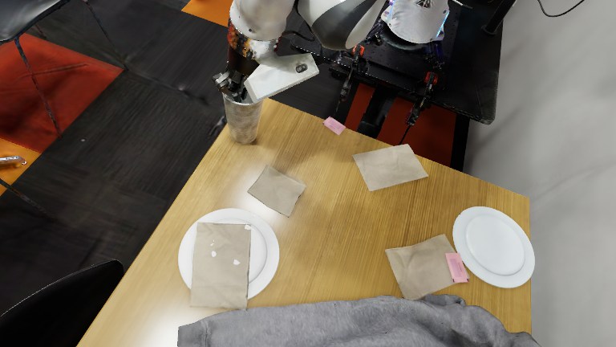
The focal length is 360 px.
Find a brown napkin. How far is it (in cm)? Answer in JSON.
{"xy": [208, 271], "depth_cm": 65.1}
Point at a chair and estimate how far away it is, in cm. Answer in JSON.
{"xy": [35, 10], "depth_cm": 143.4}
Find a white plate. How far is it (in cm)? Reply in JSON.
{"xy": [476, 238], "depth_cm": 78.2}
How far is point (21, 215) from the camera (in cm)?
142.8
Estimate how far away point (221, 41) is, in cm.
217.1
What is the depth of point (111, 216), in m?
1.484
